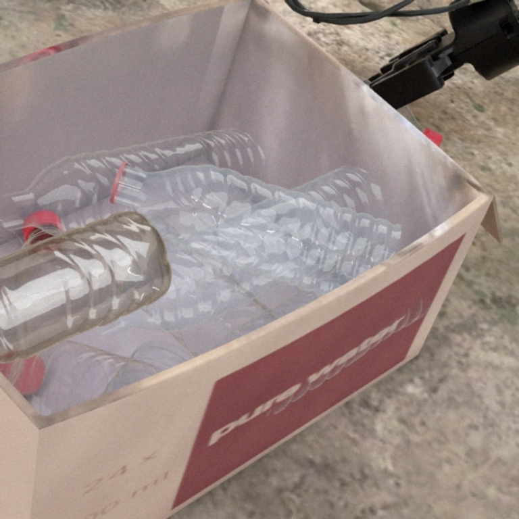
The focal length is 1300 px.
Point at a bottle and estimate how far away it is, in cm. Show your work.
Position in the image: (200, 198)
Endpoints: (238, 267), (265, 183)
Span in the image = sqrt((265 - 238)^2 + (267 - 183)^2) = 88 px
Actual span: about 5.9 cm
Distance from the camera = focal length * actual span / span in the image = 1300 * 5.9 / 88 = 87.2 cm
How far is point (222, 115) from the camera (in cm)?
107.8
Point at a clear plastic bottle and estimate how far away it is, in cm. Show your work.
Position in the image: (62, 298)
Endpoints: (55, 236), (92, 328)
Span in the image = sqrt((92 - 55)^2 + (328 - 236)^2) = 99 px
Actual span: about 6.3 cm
Distance from the camera = focal length * actual span / span in the image = 1300 * 6.3 / 99 = 82.7 cm
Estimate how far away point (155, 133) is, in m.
1.04
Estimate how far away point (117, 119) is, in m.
1.00
